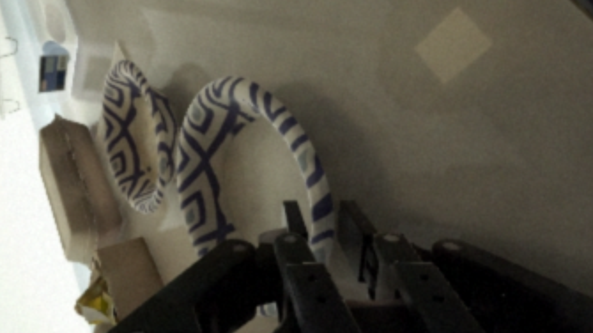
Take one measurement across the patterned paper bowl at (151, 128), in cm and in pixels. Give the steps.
Physical size ≈ 13.8 cm
Edges: (140, 71), (140, 212)
Apparent size = 212 - 71 = 141 px
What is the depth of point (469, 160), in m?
0.140
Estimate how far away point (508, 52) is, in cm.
12.4
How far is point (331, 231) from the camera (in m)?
0.161
